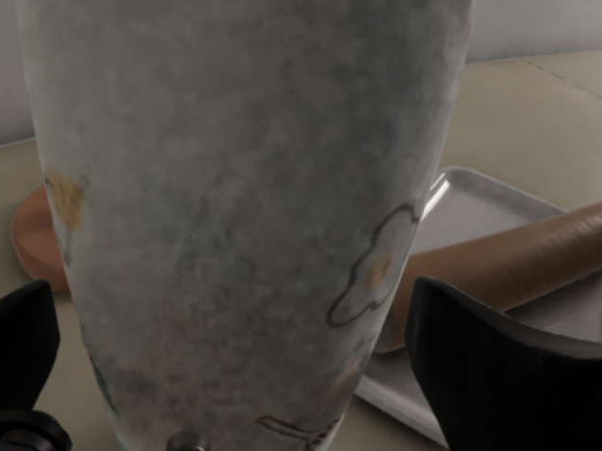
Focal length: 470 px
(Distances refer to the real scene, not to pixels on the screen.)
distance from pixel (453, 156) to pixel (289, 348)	41.9cm
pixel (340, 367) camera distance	9.0cm
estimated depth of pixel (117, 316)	7.5cm
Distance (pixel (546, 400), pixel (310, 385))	4.5cm
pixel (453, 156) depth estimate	45.5cm
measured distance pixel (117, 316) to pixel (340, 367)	4.4cm
